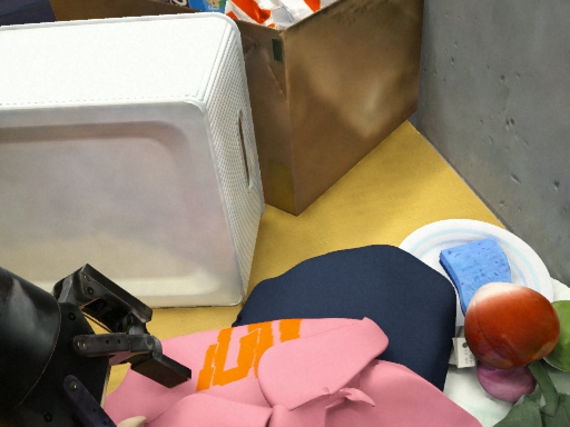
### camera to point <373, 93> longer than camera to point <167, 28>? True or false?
true

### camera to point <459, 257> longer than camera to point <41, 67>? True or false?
true

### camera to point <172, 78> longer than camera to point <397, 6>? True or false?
false

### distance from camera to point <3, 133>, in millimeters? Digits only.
549

